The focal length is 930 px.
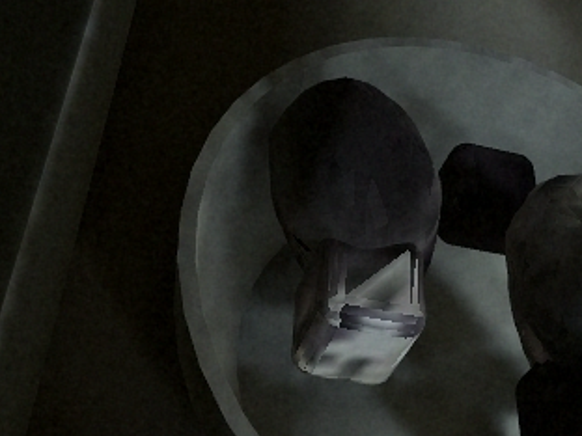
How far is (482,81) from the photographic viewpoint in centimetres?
21.6

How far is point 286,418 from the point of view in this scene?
195 millimetres

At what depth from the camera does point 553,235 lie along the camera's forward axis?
6.35 inches

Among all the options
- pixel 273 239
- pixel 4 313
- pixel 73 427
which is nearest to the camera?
pixel 4 313

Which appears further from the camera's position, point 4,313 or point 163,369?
point 163,369

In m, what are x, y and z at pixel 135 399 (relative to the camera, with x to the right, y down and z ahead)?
(-0.032, 0.037, 0.200)

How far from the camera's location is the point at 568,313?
15.9cm

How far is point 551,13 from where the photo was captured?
12.43 inches

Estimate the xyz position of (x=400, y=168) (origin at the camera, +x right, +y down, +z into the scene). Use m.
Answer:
(0.019, -0.009, 0.162)

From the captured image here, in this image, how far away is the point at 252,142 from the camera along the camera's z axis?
0.634 feet

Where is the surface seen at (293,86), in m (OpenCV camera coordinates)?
(0.001, -0.028, 0.194)

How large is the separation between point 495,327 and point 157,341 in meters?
0.08

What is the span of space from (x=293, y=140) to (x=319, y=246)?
0.02 m

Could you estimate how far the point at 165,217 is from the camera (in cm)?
22.7

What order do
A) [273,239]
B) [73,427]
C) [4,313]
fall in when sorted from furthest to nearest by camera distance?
1. [273,239]
2. [73,427]
3. [4,313]

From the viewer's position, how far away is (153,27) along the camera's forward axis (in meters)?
0.26

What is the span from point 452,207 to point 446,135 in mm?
37

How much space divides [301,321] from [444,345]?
58 millimetres

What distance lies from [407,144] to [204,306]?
0.05m

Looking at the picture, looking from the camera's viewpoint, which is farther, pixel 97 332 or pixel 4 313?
pixel 97 332

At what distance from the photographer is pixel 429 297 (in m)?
0.22

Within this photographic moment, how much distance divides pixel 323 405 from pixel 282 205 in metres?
0.05
